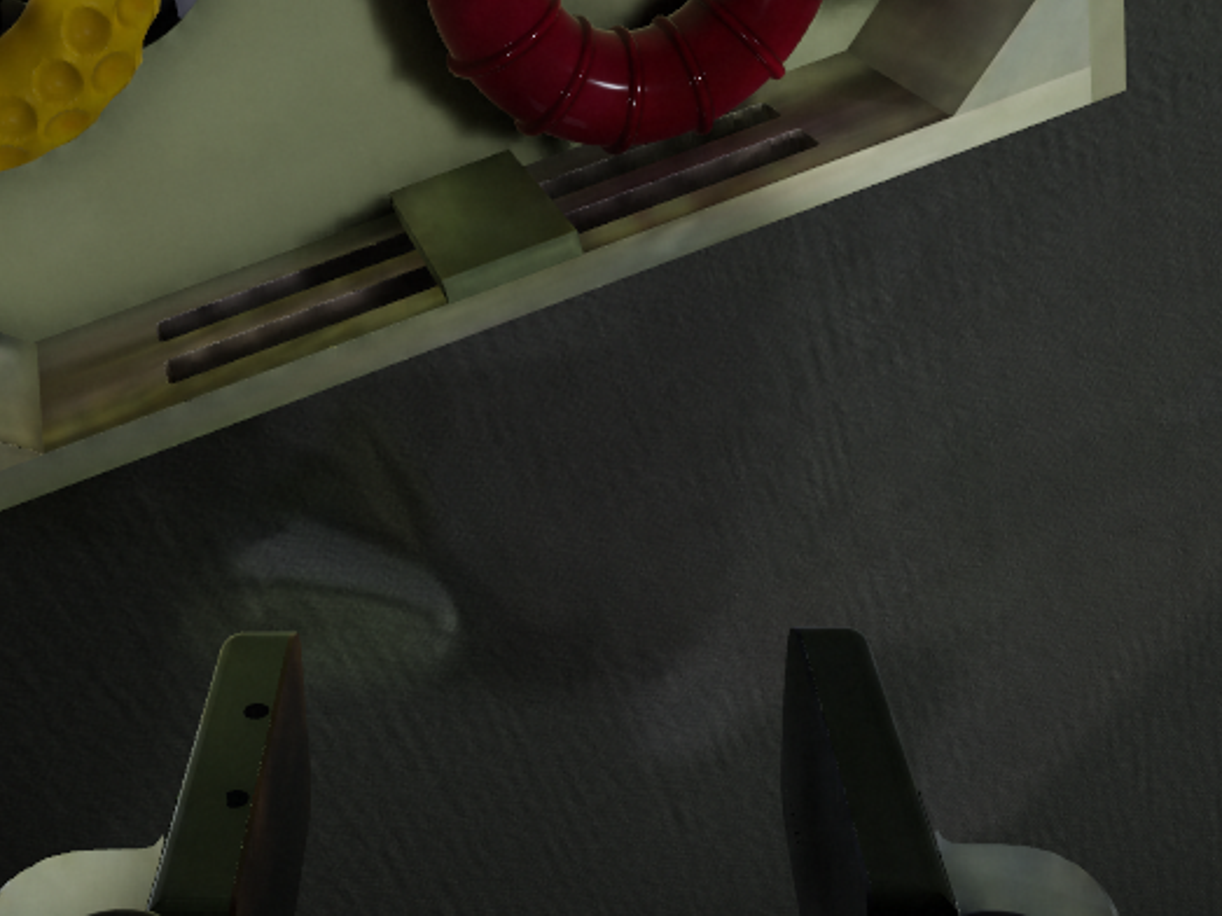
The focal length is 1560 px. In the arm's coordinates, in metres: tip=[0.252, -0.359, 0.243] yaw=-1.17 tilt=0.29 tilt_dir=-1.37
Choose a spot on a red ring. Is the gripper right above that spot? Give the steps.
Red ring: pixel (746, 29)
Going straight down, the gripper lands at: (243, 60)
Gap right in the image ≈ 0.104 m
Gap up in the image ≈ 0.006 m
Image right, in the arm's axes = (cos(yaw), sin(yaw)) = (cos(-1.17), sin(-1.17)) = (0.390, -0.921)
Image up, in the arm's axes = (-sin(yaw), cos(yaw)) = (0.921, 0.390)
Move = gap right × image right + gap up × image up = 0.104 × (0.390, -0.921) + 0.006 × (0.921, 0.390) = (0.046, -0.093) m
New position = tip + move = (0.252, -0.359) + (0.046, -0.093) = (0.298, -0.452) m
Distance to move = √(0.046² + (-0.093)²) = 0.104 m
Lined up (within 0.02 m)? 0.104 ≥ 0.02, so no
